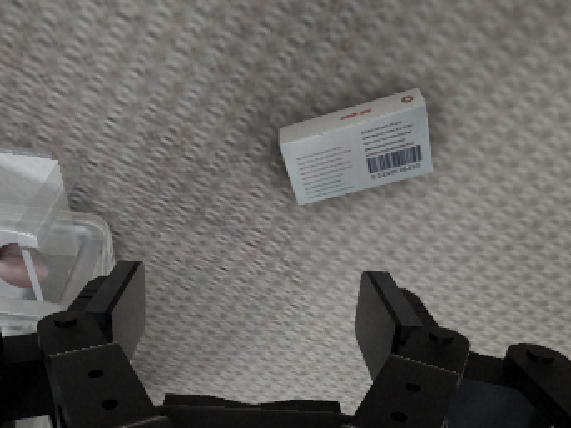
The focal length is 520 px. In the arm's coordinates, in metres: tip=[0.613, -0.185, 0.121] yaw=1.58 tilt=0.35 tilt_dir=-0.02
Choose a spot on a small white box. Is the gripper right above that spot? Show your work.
Small white box: at (365, 152)
Where the gripper would land: (257, 149)
Error right in the picture ≈ 0.042 m
Error up in the picture ≈ 0.010 m
Picture right, in the arm's axes = (cos(yaw), sin(yaw)) = (cos(1.58), sin(1.58)) = (-0.009, 1.000)
Picture up, in the arm's axes = (-sin(yaw), cos(yaw)) = (-1.000, -0.009)
Move = error right × picture right + error up × picture up = 0.042 × (-0.009, 1.000) + 0.010 × (-1.000, -0.009) = (-0.010, 0.042) m
Goal = tip + move = (0.613, -0.185) + (-0.010, 0.042) = (0.603, -0.143) m
Distance to move = √((-0.010)² + 0.042²) = 0.043 m
Lined up (within 0.02 m)? 0.043 ≥ 0.02, so no
